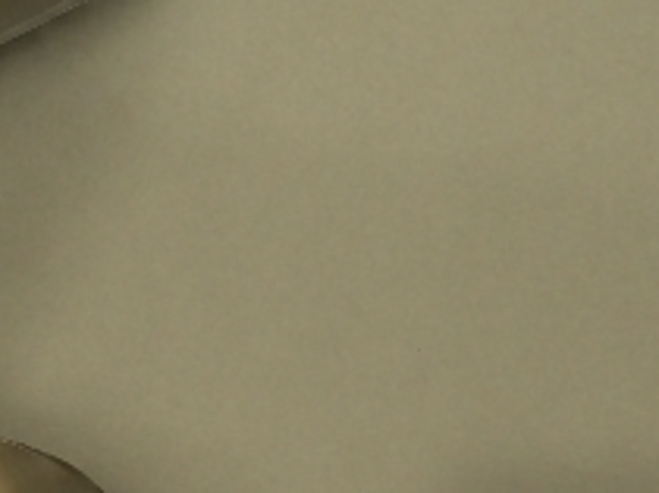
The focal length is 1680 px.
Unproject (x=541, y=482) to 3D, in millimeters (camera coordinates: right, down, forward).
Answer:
(28, 32, 225)

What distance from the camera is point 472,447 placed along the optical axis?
22.7 centimetres

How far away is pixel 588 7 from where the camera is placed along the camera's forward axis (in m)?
0.274

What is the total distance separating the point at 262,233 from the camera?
24.4cm

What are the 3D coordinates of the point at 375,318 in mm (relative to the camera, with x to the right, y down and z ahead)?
(6, 10, 237)

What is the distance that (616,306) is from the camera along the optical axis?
9.51 inches

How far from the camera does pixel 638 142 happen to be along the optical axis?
10.19 inches

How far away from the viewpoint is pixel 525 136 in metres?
0.258

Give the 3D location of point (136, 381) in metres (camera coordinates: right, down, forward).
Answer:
(-0.026, 0.018, 0.229)

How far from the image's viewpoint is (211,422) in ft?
0.742

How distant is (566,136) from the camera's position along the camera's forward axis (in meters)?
0.258

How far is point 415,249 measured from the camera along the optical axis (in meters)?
0.244
